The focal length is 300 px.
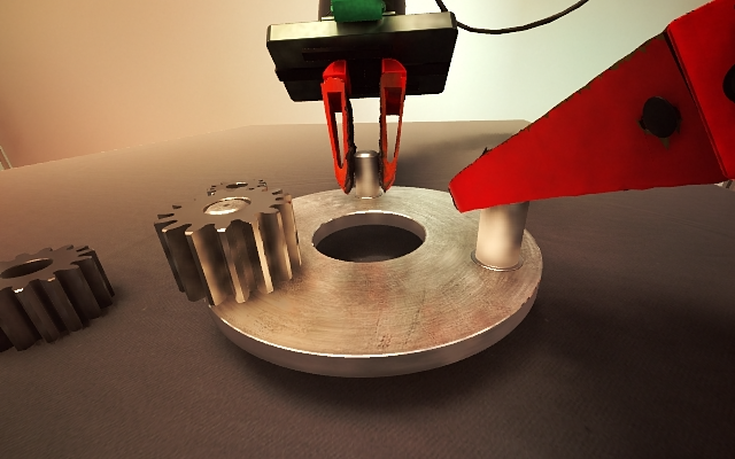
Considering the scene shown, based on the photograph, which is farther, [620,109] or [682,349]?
[682,349]

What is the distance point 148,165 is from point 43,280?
403 millimetres

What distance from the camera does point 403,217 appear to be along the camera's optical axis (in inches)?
5.95

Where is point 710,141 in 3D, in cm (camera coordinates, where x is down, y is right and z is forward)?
(-1.4, 5.4, 4.8)

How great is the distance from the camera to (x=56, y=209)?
0.894 feet

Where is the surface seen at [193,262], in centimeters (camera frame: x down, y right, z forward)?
(1.0, -5.3, 9.2)

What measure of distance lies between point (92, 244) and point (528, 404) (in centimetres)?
26.1

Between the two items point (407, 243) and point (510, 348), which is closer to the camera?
point (510, 348)

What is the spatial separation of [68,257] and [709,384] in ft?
0.789

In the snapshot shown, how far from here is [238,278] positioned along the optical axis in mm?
90

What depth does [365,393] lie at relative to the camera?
9.4 centimetres

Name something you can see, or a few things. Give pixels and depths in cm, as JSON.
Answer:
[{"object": "silver round plate", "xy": [303, 316], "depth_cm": 8.7}, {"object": "gear", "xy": [200, 266], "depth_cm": 8.6}]

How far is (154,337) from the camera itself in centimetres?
11.9

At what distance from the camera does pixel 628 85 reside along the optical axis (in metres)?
0.054

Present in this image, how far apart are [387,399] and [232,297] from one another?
0.191 ft

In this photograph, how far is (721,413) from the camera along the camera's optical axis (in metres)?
0.084

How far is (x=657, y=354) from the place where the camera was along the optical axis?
10.3cm

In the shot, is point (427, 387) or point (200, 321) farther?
point (200, 321)
